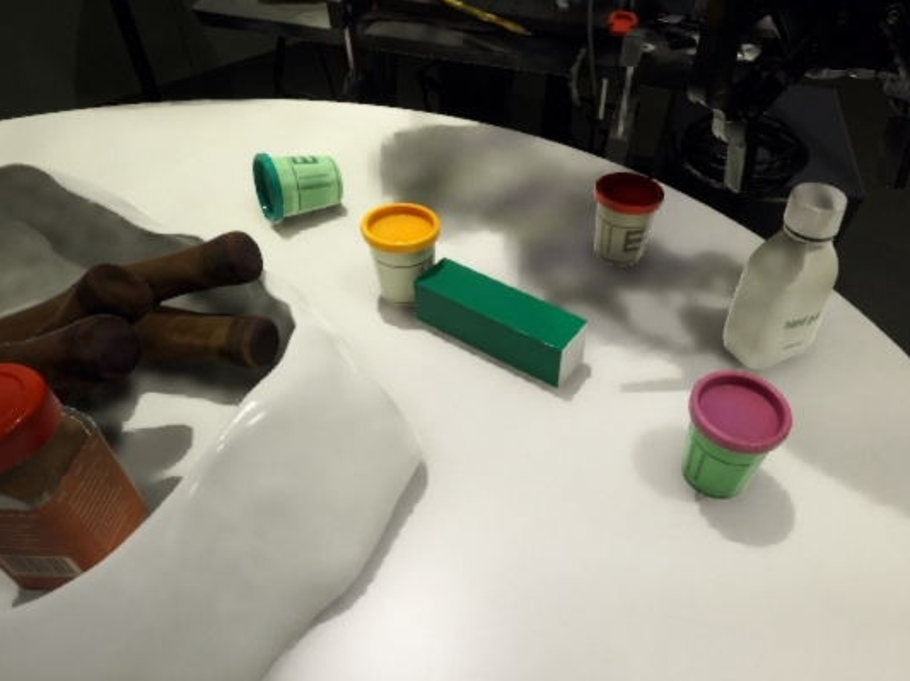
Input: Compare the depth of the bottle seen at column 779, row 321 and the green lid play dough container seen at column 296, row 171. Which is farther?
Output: green lid play dough container
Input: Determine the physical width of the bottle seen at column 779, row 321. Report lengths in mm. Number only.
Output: 59
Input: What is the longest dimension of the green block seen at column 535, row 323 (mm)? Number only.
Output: 118
